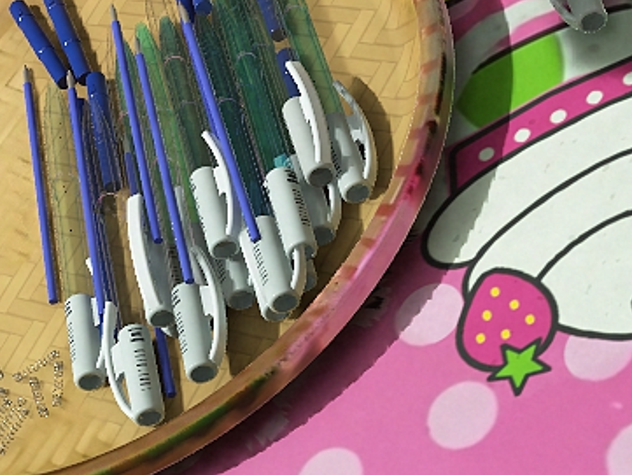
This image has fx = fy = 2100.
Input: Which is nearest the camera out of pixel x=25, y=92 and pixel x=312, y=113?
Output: Pixel x=312, y=113
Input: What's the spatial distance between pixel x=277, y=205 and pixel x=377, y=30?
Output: Approx. 8.5 cm
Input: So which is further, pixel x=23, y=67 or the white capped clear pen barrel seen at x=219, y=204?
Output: Pixel x=23, y=67
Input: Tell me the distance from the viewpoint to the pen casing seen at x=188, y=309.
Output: Approx. 64.8 cm
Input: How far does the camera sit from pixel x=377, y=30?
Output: Approx. 70.8 cm
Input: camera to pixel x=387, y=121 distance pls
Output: Approx. 68.0 cm
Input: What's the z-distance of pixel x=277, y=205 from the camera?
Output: Approx. 65.6 cm
